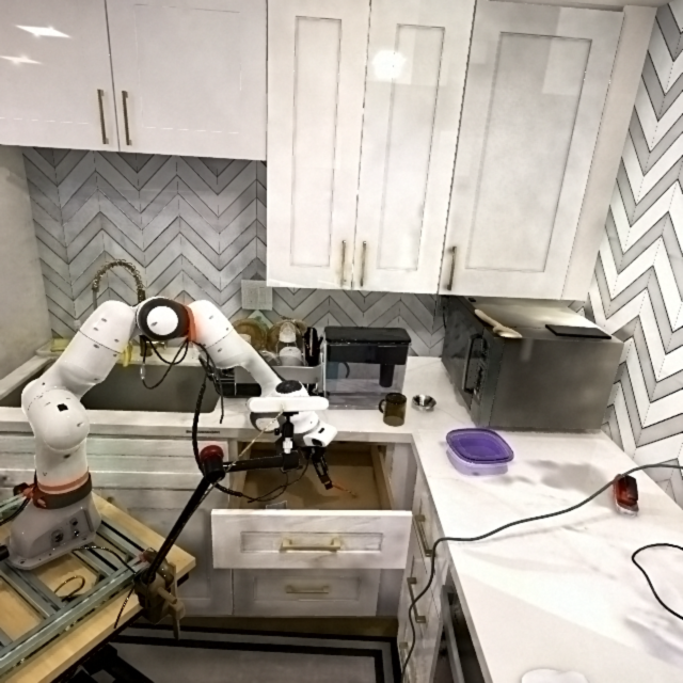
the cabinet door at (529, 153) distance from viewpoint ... 5.2 ft
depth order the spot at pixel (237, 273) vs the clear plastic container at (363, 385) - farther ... The spot at pixel (237, 273)
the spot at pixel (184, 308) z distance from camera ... 3.9 ft
